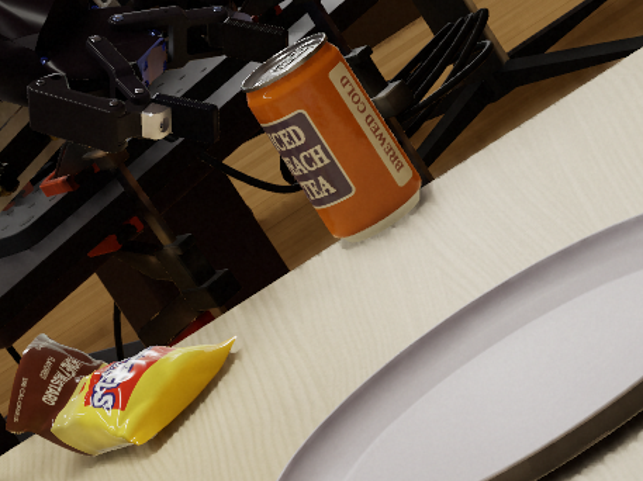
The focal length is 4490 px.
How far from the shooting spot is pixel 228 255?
297.8cm

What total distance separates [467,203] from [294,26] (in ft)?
1.91

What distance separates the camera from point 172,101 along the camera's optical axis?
7.955ft

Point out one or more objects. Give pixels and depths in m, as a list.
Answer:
- orange drink can [308,134]: 2.421 m
- yellow snack packet [144,402]: 2.321 m
- light gray plate [425,421]: 2.064 m

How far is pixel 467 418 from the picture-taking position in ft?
6.65

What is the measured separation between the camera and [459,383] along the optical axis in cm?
208.9

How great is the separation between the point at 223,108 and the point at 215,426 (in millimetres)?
602

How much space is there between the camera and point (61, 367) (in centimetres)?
238.9

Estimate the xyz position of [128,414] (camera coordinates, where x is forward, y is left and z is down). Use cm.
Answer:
(231.6, 9.9, 9.0)

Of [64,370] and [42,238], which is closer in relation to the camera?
[64,370]

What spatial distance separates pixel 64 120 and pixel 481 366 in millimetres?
420

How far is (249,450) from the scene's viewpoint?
2.21m

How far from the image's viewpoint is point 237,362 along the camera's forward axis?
2.37 m

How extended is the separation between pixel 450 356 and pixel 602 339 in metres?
0.13

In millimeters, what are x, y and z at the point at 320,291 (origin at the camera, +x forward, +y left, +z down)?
(2403, 1, 27)

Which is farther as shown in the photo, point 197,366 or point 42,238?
point 42,238

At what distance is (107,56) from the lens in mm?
2454
